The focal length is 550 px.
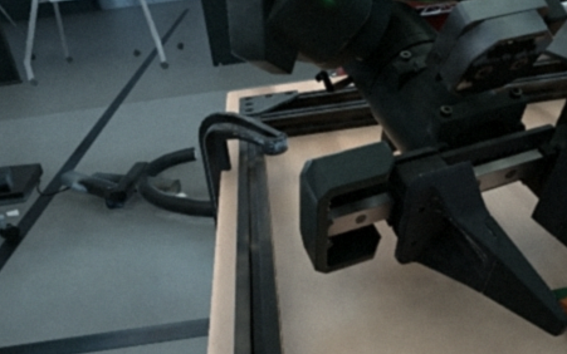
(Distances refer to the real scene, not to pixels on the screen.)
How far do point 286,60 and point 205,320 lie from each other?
134.9cm

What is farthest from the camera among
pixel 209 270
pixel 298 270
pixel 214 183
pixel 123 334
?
pixel 209 270

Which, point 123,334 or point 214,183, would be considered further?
point 123,334

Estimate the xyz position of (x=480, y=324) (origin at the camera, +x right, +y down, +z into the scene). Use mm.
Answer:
(90, 67, 248)

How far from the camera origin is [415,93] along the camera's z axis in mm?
276

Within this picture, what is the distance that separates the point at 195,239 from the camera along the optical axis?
1934 mm

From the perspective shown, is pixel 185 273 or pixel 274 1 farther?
pixel 185 273

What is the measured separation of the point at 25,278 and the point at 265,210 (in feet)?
5.776

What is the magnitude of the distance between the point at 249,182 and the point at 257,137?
4.2 centimetres

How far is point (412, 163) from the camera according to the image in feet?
0.795

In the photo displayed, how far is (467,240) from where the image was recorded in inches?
9.39

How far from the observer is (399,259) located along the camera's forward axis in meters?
0.259

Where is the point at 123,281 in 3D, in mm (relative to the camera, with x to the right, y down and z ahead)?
(-504, 332, 1750)

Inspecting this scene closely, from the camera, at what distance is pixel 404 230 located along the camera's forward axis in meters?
0.243

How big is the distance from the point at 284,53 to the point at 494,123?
10.9cm

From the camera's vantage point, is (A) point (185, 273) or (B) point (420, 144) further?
(A) point (185, 273)

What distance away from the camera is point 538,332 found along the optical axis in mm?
239

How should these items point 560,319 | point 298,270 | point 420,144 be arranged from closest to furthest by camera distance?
point 560,319
point 420,144
point 298,270

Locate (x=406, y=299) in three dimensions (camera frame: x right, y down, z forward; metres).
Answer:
(0.061, 0.061, 0.271)

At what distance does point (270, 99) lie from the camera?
538 millimetres

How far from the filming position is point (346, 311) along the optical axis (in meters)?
0.268

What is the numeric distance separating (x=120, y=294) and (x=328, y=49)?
156.7 centimetres

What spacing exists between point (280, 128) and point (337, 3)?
0.250 meters
